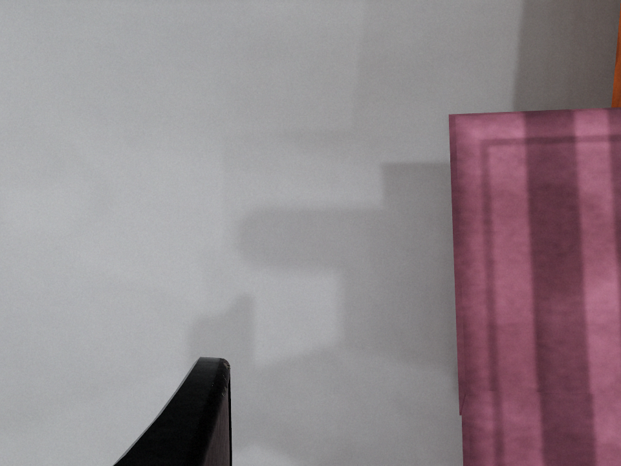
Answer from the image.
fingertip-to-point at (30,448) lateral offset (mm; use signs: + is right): -148
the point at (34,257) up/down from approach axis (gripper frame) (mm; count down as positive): 38
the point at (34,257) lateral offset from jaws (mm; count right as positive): -150
